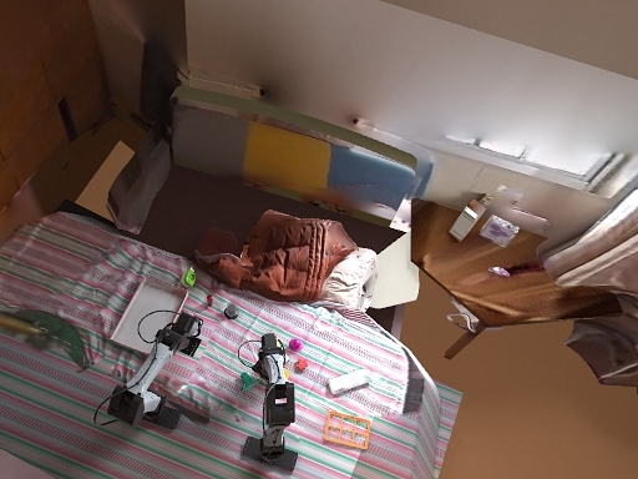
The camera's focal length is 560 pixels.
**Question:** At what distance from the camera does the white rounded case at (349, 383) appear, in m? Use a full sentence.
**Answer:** From the viewpoint of this photo, the white rounded case at (349, 383) is 2.22 meters away.

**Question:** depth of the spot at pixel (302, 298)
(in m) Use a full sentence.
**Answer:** From where the picture was taken, the spot at pixel (302, 298) is about 2.38 meters away.

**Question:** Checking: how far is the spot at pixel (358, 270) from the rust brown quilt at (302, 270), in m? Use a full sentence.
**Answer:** distance from the spot at pixel (358, 270) to the rust brown quilt at (302, 270) is roughly 0.27 meters

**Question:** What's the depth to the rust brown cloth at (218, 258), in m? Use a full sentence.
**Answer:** In this image, the depth of the rust brown cloth at (218, 258) is roughly 2.32 meters.

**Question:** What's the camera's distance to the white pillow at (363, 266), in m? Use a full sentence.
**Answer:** Along the camera's viewing axis, the white pillow at (363, 266) is 2.49 meters out.

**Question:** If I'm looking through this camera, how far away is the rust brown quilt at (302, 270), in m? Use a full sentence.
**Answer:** The rust brown quilt at (302, 270) lies at roughly 2.38 meters from the camera.

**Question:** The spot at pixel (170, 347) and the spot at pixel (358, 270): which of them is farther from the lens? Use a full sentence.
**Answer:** Between the spot at pixel (170, 347) and the spot at pixel (358, 270), the object deeper in the scene is the spot at pixel (358, 270).

